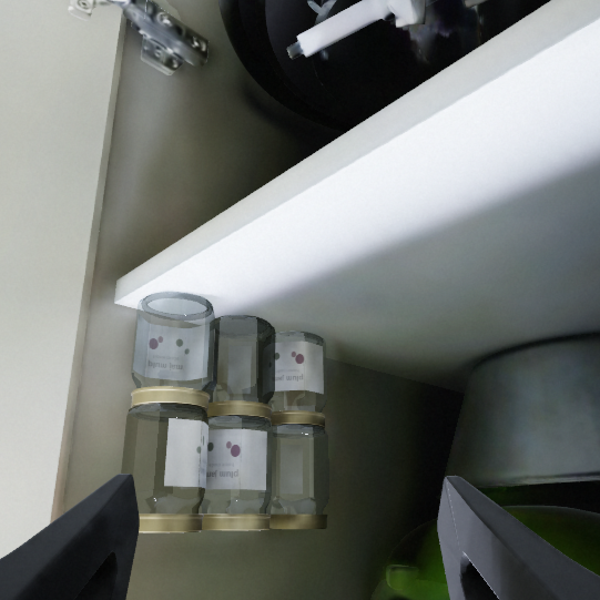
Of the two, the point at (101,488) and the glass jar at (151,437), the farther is the glass jar at (151,437).
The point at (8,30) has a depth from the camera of 0.367 m.
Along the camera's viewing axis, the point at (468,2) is 0.380 m out.
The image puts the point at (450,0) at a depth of 0.487 m.
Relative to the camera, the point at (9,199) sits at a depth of 0.333 m.
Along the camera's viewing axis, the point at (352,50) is 0.475 m out.
